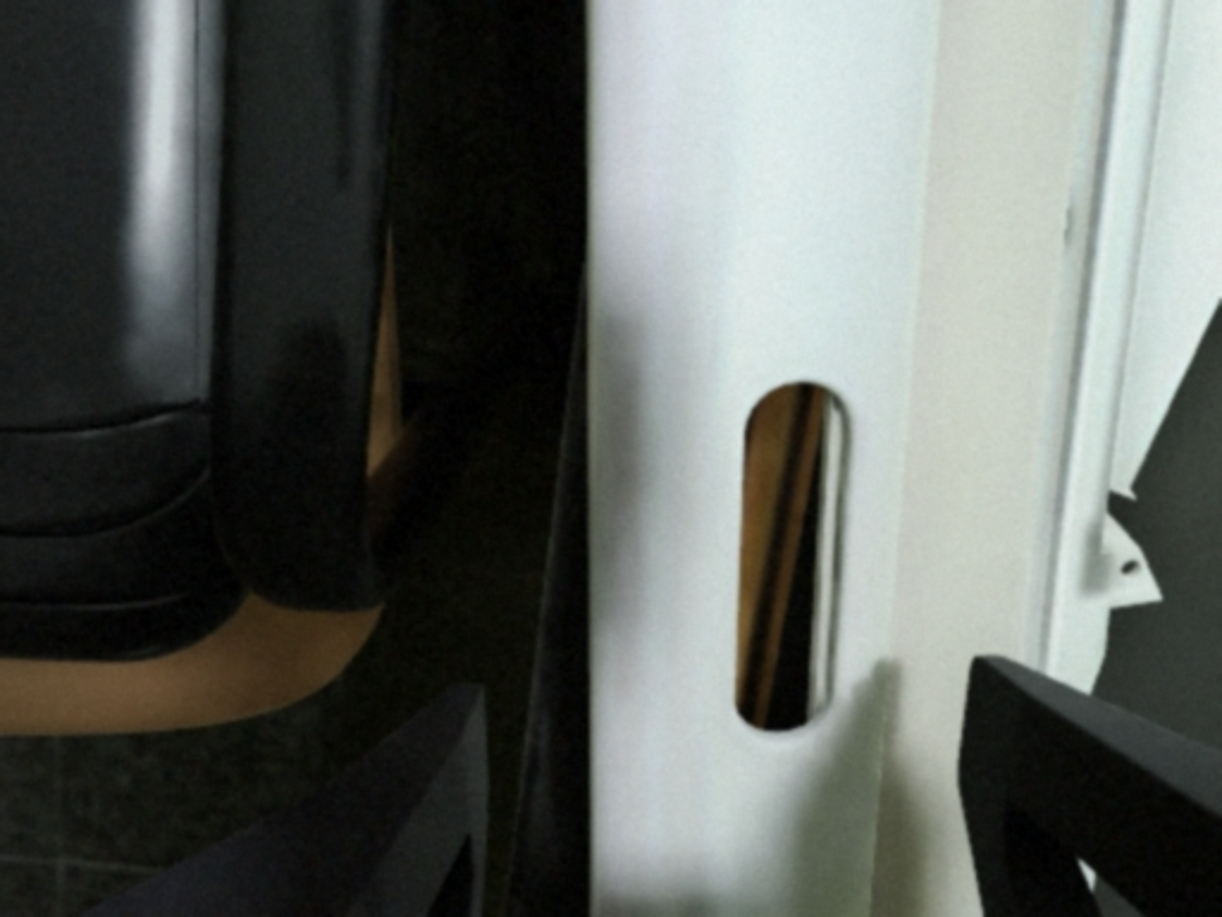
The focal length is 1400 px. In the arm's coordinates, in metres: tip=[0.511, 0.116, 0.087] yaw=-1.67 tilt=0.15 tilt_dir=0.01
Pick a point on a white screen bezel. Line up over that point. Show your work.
White screen bezel: pixel (800, 175)
Spot straight below the gripper: (714, 657)
Offset right in the picture: about 0.006 m
Offset up in the picture: about 0.051 m
Picture right, in the arm's axes = (cos(yaw), sin(yaw)) = (cos(-1.67), sin(-1.67)) = (-0.099, -0.995)
Picture up, in the arm's axes = (-sin(yaw), cos(yaw)) = (0.995, -0.099)
Move = offset right * picture right + offset up * picture up = 0.006 * (-0.099, -0.995) + 0.051 * (0.995, -0.099) = (0.050, -0.011) m
Target = tip + move = (0.511, 0.116) + (0.050, -0.011) = (0.561, 0.105) m
Length of the move = sqrt(0.050^2 + (-0.011)^2) = 0.051 m
Lined up before the move (within 0.02 m)? 0.051 >= 0.02, so no
